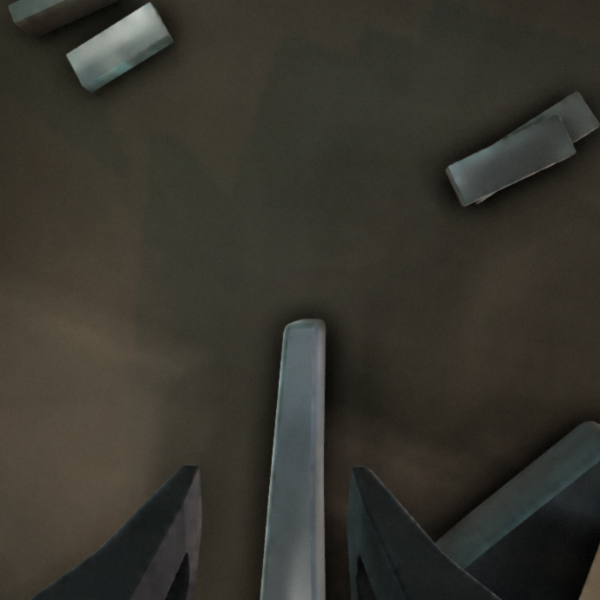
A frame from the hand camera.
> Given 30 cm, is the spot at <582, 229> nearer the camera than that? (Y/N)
Y
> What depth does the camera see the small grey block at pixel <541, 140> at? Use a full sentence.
The camera is separated from the small grey block at pixel <541, 140> by 13.3 cm.
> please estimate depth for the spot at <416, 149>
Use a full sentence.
The camera sees the spot at <416, 149> at a depth of 14.6 cm.
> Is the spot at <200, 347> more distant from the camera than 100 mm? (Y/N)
Y
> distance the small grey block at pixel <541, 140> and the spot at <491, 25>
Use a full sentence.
The real-world distance between the small grey block at pixel <541, 140> and the spot at <491, 25> is approximately 3.2 cm.
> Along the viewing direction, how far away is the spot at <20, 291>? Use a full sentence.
The camera is separated from the spot at <20, 291> by 15.7 cm.
